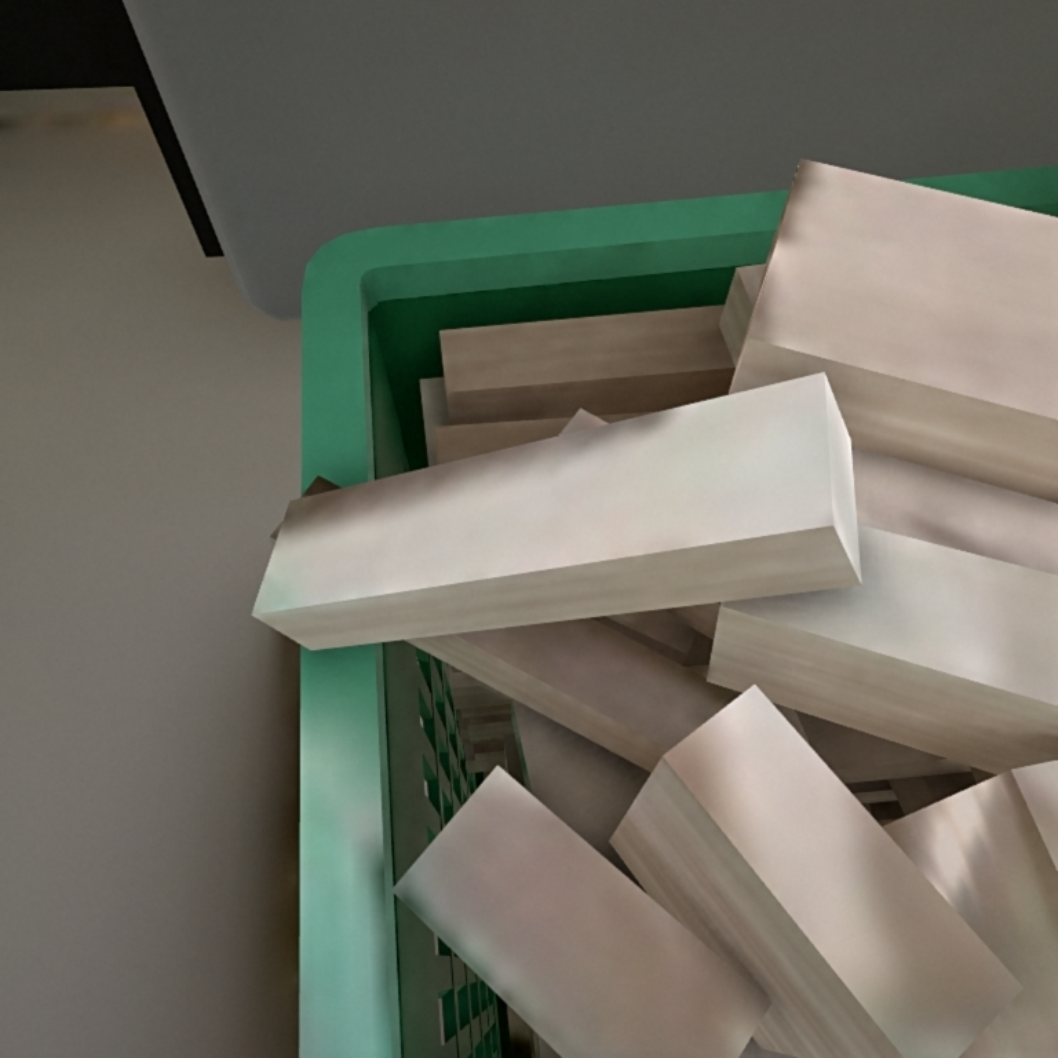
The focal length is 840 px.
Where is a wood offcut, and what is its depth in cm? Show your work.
Pixel: (594, 499)
Edge pixels: (541, 440), (562, 621)
Size in pixels = √((562 − 541)² + (621 − 440)²) = 182 px
Physical size ≈ 2.9 cm
Depth = focal length × physical size ÷ size in pixels = 840 × 2.9 ÷ 182 = 13.4 cm
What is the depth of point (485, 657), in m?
0.173
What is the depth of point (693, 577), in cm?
11.9
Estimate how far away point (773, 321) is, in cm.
14.2
